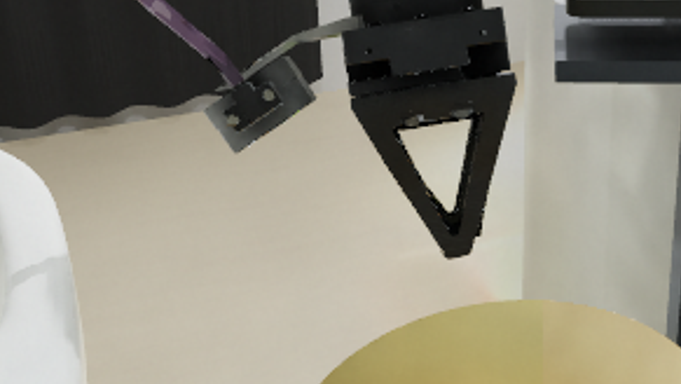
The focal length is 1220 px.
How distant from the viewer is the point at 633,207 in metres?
1.277

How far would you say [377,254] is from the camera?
231.1 centimetres

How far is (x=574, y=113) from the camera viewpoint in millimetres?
1371

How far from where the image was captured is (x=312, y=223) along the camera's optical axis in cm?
244.5

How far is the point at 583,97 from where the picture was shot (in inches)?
52.85

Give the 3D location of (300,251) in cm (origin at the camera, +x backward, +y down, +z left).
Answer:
(-233.9, 11.4, 7.4)

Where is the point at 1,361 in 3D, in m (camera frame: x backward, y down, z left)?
(-0.419, 0.057, 0.112)

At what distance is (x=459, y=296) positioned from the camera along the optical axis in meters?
2.147

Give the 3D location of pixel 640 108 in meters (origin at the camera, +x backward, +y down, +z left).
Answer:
(-1.228, -0.086, -0.306)

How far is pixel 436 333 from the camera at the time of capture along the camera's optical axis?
0.546 m

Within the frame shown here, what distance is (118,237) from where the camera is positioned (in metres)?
2.438

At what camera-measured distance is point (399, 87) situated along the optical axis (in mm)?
495

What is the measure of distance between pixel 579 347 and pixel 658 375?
0.139 ft
